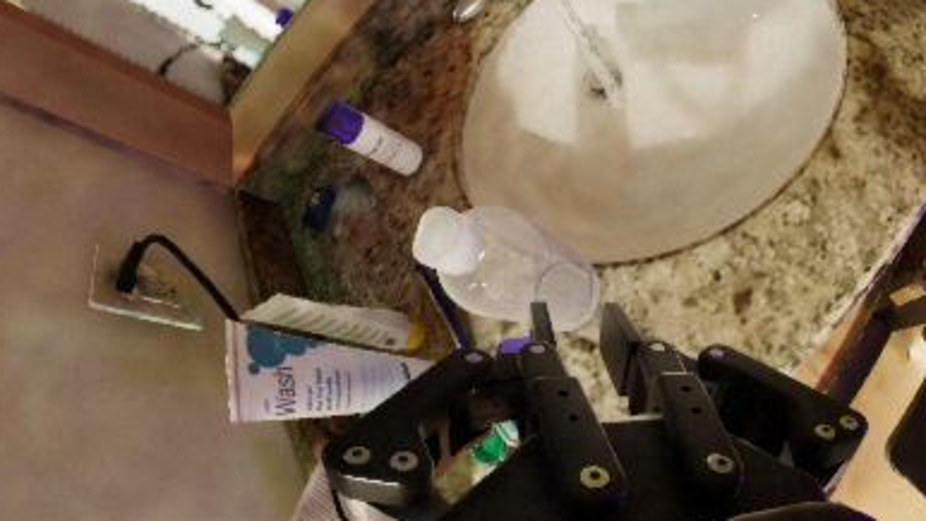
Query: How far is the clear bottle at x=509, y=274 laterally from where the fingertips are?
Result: Probably 2.5 cm to the left.
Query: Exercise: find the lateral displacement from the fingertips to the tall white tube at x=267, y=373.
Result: About 16.5 cm to the left.
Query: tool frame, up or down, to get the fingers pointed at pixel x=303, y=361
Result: In the tool frame, pointing straight at pixel x=303, y=361 requires the gripper to move down.
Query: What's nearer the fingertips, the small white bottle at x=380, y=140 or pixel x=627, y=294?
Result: Pixel x=627, y=294 is nearer.
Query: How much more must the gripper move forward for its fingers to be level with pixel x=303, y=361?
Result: 5.9 cm along the approach axis.
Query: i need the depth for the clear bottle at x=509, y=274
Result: About 20.1 cm from the camera.
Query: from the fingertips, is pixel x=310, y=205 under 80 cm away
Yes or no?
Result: Yes
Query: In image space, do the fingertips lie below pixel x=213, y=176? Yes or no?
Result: Yes.
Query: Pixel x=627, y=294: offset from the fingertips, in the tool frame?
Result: Using the gripper's own axes, the move from the fingertips to pixel x=627, y=294 is 6.3 cm to the right, 3.7 cm down and 12.3 cm forward.
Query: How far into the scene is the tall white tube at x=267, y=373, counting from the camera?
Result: The depth is 22.2 cm.
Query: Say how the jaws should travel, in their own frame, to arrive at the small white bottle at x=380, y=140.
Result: Move 14.4 cm to the left, 6.8 cm up and 24.6 cm forward.
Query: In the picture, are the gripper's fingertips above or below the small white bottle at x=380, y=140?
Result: The gripper's fingertips appear below the small white bottle at x=380, y=140 in the picture.
